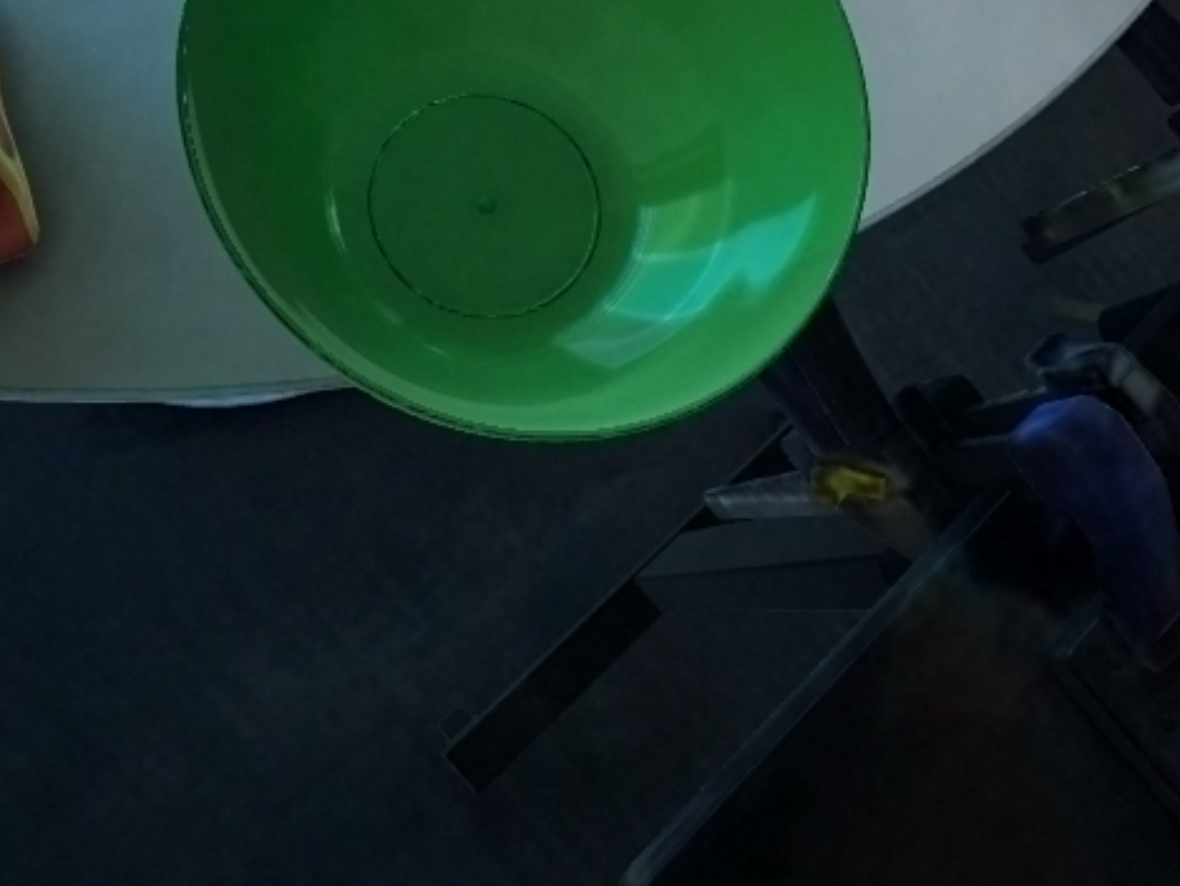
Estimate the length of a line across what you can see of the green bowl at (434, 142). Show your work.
Physical size ~ 15.5 cm
Edge pixels: (179, 119), (869, 119)
Size in the image = 869 - 179 = 690 px
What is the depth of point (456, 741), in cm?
123.3
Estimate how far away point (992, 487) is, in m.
0.43
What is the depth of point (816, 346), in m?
0.45
